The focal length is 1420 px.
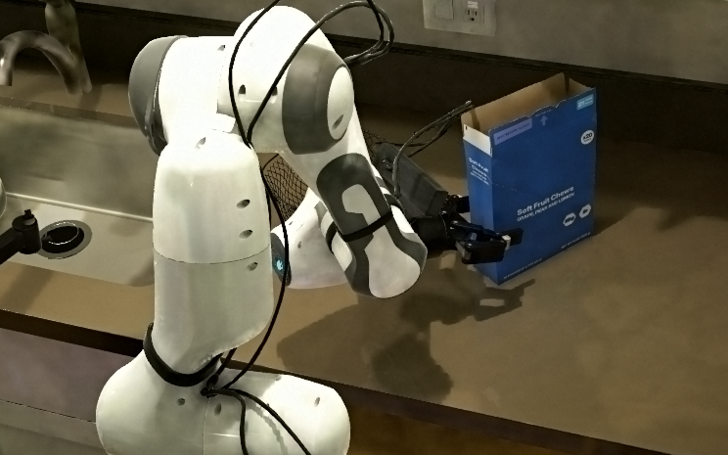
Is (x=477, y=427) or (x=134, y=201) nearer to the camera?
(x=477, y=427)

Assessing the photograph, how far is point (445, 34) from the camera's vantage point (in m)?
2.22

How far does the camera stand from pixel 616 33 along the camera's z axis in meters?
2.11

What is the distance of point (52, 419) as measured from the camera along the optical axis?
215.0 centimetres

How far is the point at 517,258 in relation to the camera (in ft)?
6.40

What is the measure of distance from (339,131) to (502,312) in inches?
25.82

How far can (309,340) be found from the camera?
6.245ft

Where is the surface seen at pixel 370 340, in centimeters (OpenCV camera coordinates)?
(0.8, 14.9, 189.4)

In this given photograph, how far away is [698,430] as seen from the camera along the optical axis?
5.662 feet

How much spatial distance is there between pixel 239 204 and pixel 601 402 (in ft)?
2.23

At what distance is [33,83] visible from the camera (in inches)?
97.02

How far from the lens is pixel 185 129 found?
1.31m

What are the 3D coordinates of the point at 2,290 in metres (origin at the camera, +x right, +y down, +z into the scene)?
(-0.519, 0.090, 2.036)

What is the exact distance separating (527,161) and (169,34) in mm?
797

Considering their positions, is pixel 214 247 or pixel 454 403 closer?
pixel 214 247

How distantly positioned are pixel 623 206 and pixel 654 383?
1.167ft

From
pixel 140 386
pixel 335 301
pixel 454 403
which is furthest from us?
pixel 335 301
